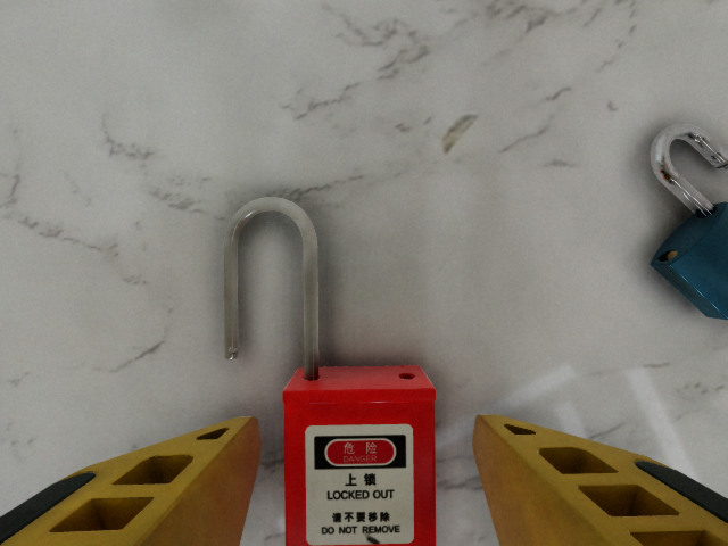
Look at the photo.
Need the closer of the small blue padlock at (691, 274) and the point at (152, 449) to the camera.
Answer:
The point at (152, 449).
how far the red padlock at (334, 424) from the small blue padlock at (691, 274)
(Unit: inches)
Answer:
4.2 inches.
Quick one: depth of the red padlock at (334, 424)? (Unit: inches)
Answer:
3.1 inches.
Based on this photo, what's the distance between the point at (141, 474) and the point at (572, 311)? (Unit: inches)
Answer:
4.7 inches.
